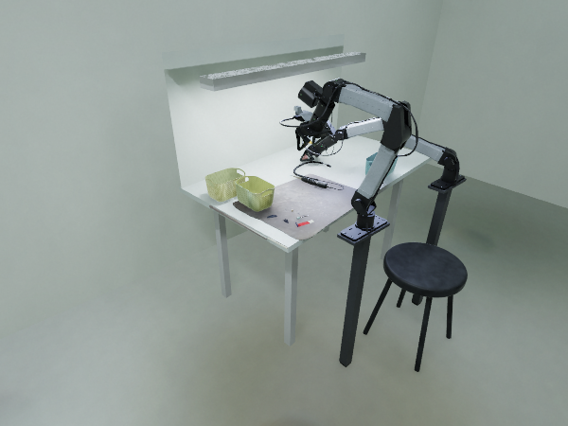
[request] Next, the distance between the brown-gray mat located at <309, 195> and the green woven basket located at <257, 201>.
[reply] About 0.28 meters.
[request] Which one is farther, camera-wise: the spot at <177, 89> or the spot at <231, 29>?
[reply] The spot at <231, 29> lies farther out.
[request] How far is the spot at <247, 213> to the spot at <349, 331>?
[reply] I get 0.68 meters.
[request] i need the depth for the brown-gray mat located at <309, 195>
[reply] The brown-gray mat located at <309, 195> sits about 1.64 meters away.
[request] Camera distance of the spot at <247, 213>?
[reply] Depth: 1.50 meters.
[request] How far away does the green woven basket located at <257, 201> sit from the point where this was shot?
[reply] Estimated at 1.47 meters.
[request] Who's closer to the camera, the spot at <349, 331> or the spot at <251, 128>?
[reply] Should be the spot at <349, 331>.
